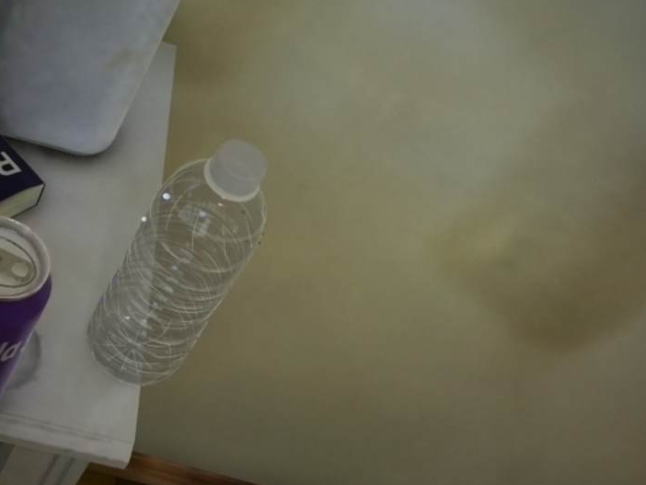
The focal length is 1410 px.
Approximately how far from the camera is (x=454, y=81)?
3.799 feet

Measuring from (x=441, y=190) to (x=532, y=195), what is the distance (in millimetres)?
81

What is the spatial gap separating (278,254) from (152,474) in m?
0.405

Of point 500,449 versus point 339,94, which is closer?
point 339,94

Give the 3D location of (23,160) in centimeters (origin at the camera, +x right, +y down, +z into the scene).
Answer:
(-19.3, -5.3, 91.3)

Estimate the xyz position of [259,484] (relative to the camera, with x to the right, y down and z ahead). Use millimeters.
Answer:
(-73, 281, 1640)

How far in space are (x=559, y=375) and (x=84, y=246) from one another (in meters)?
0.681

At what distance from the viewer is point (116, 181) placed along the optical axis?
3.179 feet

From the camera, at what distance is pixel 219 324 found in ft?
4.640

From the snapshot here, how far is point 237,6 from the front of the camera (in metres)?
1.108

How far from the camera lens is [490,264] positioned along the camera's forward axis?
1.330m

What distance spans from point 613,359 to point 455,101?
0.396 metres

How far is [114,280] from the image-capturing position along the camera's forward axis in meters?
0.829

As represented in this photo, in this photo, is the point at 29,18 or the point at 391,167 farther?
the point at 391,167

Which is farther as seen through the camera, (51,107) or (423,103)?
(423,103)

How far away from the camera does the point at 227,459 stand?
160.2cm

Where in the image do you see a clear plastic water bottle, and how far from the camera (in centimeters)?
[193,226], 75.7 centimeters

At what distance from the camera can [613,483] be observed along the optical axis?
1.610m
